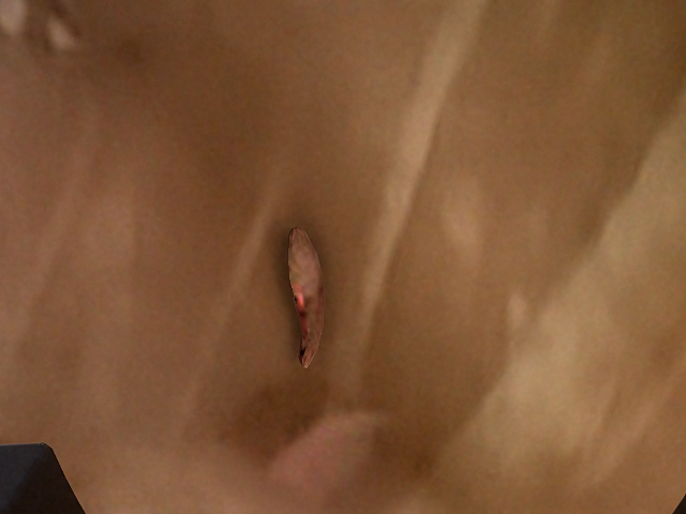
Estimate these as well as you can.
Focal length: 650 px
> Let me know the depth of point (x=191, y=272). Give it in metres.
Maybe 0.185 metres.
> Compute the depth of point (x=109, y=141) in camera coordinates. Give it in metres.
I'd estimate 0.176 metres.
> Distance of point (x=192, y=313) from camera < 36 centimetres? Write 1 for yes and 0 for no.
1
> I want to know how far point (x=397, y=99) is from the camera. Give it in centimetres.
18.0 centimetres or so.
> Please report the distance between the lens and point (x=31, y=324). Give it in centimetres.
Approximately 18.4 centimetres.
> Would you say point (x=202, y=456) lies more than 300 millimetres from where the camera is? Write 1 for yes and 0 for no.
0
